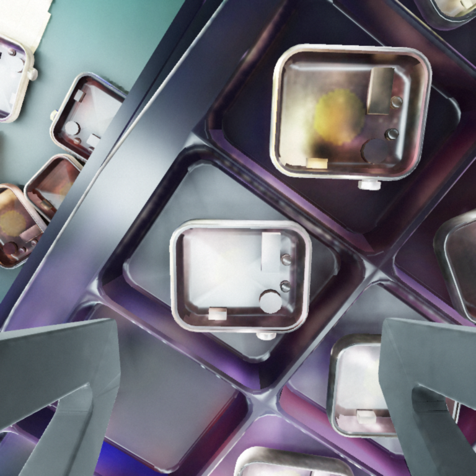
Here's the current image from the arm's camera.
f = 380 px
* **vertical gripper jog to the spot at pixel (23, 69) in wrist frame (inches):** 3 up
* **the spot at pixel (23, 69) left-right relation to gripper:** left
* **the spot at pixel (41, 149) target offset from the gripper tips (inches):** 5 left, then 2 up, then 6 forward
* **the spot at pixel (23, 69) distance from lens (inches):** 8
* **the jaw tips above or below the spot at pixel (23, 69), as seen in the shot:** below
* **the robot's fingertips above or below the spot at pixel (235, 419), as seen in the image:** above
